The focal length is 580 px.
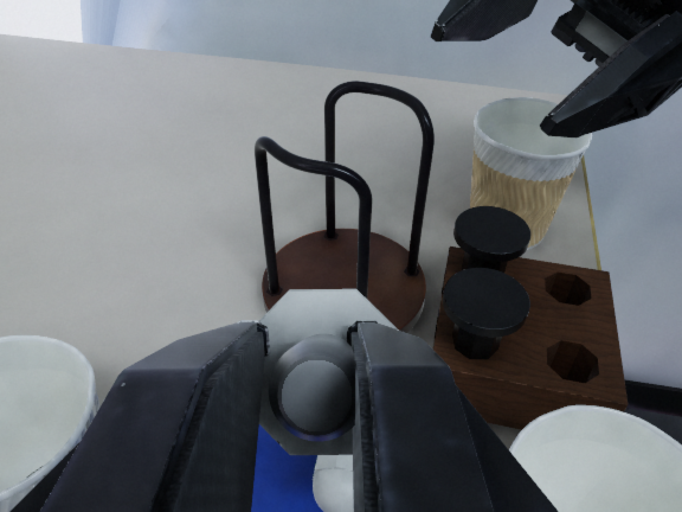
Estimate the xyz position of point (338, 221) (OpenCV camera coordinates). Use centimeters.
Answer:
(-0.2, -2.6, 43.0)

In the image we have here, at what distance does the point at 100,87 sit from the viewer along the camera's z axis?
58.4 centimetres

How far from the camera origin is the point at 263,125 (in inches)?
20.91

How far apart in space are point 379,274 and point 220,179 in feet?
0.558

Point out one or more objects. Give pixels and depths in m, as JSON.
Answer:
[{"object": "black flat-topped peg", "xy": [486, 314], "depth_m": 0.266}, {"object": "wire holder", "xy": [398, 281], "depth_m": 0.369}]

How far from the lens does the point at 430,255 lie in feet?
1.321

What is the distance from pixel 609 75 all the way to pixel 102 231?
361 millimetres

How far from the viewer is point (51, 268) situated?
390mm

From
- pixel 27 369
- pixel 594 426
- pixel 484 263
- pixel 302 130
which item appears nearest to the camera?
pixel 594 426

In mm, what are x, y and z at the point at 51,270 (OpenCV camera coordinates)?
(-194, 10, 389)

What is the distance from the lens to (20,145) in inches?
19.81

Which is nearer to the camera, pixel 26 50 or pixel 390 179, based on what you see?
pixel 390 179

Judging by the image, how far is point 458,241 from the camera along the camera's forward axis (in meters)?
0.308

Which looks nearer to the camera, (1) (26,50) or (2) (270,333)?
(2) (270,333)

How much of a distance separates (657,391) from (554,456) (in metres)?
1.092

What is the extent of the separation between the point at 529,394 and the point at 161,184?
0.320 m

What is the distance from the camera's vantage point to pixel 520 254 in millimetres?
302

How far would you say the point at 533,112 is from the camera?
0.395 meters
